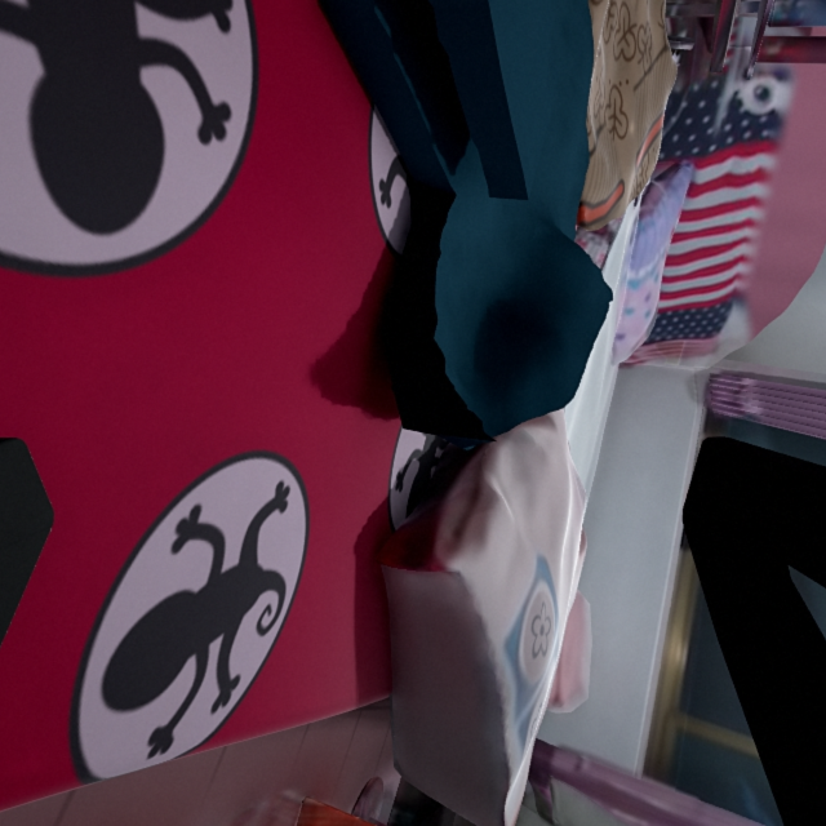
Should the hand be moved left or right to match up with the teal garment seen at (523, 302)? Format: JSON
Answer: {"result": "right"}
L/R offset to the spot at pixel (106, 403) from the tips? Report lengths in millimetres. Format: JSON Positive means left.
Answer: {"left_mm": 80}
Estimate the distance from the camera to the teal garment seen at (523, 302). Report lengths in millimetres. Format: JSON
Answer: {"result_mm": 401}
Move the jaws to point at the spot at pixel (538, 534): how far each way? Report lengths in millimetres. Format: JSON Count left and down as positive.
Answer: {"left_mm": -90, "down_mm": 240}
how much do we shift the wrist sideways to center the fingers on the spot at pixel (546, 194)
Report lengths in millimetres. Format: JSON Positive means left.
Answer: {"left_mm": -105}
how far forward must the claw go to be level with the spot at pixel (546, 194)
Report lengths in millimetres. Format: JSON
Answer: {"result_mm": 421}
